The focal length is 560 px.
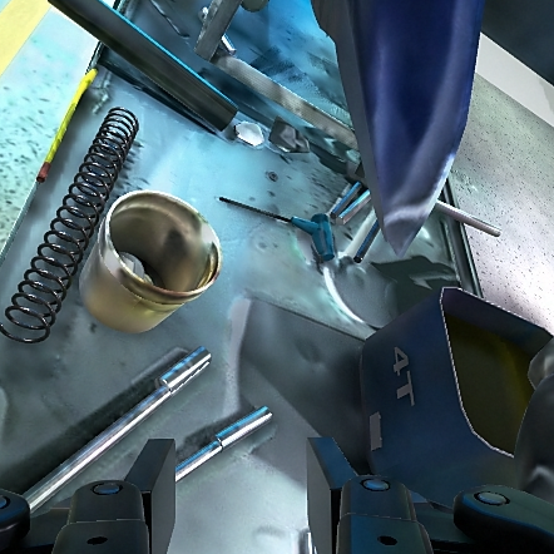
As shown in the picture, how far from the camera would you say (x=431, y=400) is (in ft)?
1.520

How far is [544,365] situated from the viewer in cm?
19.9

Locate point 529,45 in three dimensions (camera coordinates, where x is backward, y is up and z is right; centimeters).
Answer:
(-42.1, 17.4, 18.8)

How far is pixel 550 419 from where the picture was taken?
0.562ft

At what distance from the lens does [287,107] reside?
0.688 metres

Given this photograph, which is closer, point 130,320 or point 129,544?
point 129,544

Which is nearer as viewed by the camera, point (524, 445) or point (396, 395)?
point (524, 445)

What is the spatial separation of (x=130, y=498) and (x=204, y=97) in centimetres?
57.2

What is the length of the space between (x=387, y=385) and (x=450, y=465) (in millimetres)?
86

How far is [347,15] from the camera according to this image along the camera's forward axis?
0.933 ft

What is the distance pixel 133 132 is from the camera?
0.532 metres

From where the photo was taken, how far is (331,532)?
11.0 centimetres

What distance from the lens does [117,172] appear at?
488 mm

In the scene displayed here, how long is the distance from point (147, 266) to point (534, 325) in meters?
0.379

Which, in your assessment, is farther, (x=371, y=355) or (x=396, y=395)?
(x=371, y=355)

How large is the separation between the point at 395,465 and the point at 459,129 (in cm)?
32.2

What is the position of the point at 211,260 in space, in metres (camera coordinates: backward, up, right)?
(-0.437, 0.014, -0.052)
